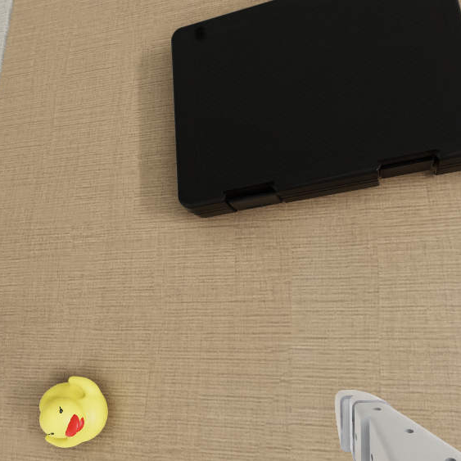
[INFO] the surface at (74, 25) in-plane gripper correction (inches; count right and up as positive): -5.5, 6.6
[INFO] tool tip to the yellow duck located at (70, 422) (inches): 5.7
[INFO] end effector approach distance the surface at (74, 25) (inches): 8.0
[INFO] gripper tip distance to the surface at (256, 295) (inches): 4.5
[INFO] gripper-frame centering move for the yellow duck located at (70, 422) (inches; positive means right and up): -3.8, -2.2
